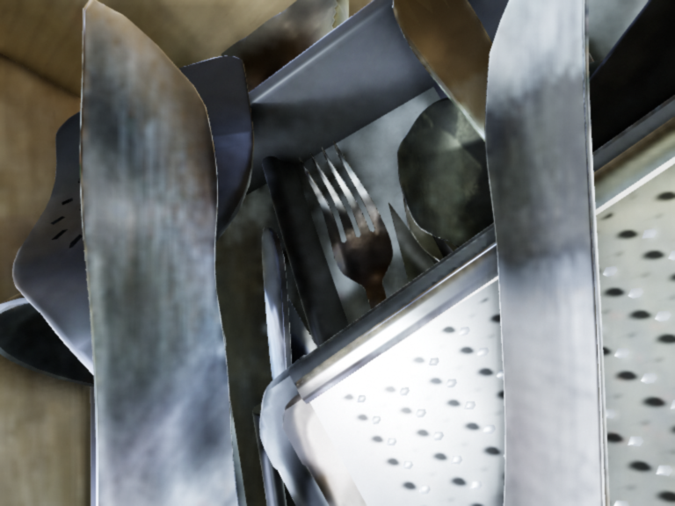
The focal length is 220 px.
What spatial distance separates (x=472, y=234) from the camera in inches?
3.43

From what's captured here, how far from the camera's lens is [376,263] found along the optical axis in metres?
0.112

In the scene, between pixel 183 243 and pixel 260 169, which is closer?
pixel 183 243

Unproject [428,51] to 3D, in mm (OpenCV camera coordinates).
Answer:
(33, -72, 81)

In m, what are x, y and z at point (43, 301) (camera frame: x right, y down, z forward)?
(-0.083, 0.014, 0.063)

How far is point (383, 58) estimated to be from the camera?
101mm

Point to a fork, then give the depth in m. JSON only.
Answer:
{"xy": [365, 262], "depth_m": 0.114}

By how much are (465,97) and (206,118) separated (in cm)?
8.3

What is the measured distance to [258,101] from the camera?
0.341 ft

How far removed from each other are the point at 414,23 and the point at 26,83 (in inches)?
9.17

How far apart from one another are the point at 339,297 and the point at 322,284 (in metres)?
0.012

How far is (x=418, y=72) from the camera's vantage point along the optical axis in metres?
0.110

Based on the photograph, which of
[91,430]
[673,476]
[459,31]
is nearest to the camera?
[673,476]

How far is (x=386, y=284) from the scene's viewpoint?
0.365 ft

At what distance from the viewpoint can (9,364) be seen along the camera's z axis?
97mm

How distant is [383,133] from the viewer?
124mm

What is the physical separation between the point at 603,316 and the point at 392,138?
11.1 centimetres

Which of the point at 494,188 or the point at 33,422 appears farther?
the point at 33,422
